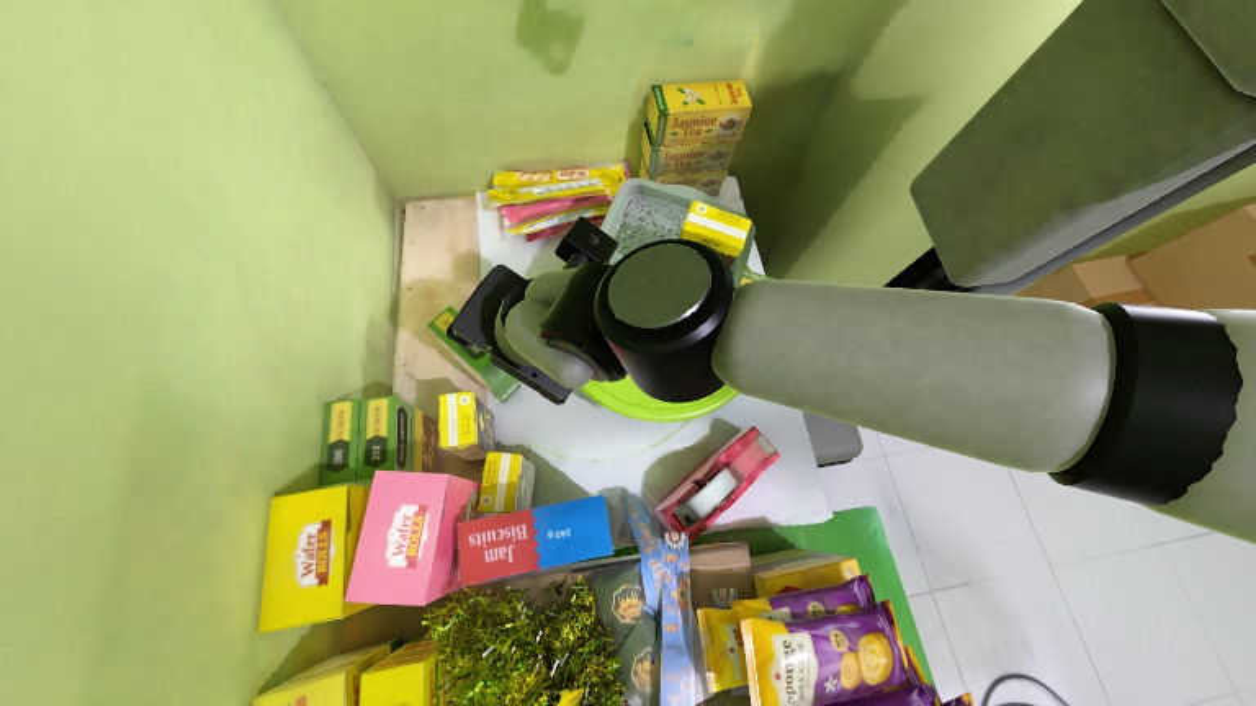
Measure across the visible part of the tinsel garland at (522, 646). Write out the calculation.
Actual span ≈ 16.8 cm
Opposite edges: (435, 655), (613, 638)
Span in pixels = √((613 - 435)² + (655 - 638)²) = 179 px
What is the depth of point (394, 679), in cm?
35.1
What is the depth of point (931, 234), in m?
0.576
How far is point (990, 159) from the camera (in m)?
0.486
